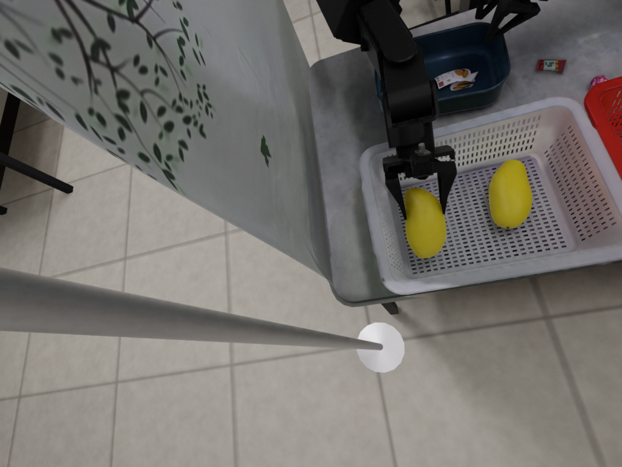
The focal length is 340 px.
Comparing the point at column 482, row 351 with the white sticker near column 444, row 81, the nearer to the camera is the white sticker near column 444, row 81.
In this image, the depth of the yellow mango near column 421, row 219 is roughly 54 centimeters.
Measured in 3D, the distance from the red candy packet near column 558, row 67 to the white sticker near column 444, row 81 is 20 centimeters.
